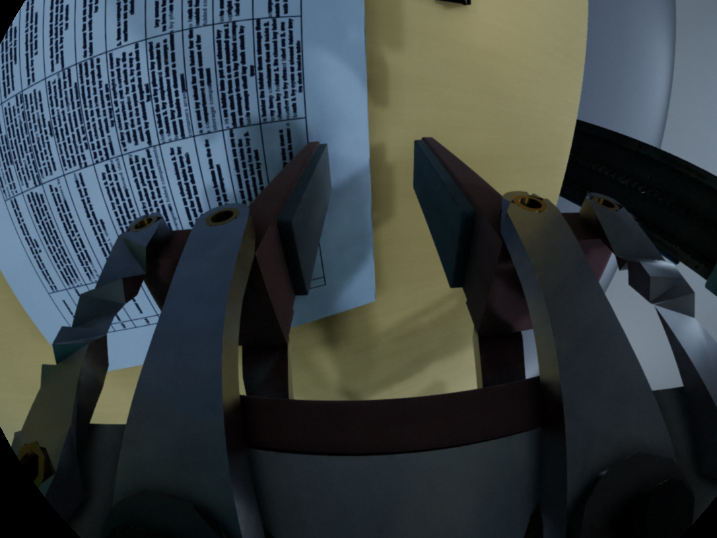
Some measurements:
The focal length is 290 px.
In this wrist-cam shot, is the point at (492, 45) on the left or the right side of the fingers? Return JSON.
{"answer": "right"}

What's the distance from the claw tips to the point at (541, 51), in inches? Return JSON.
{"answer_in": 7.0}

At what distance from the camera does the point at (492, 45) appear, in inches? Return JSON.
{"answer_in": 5.9}

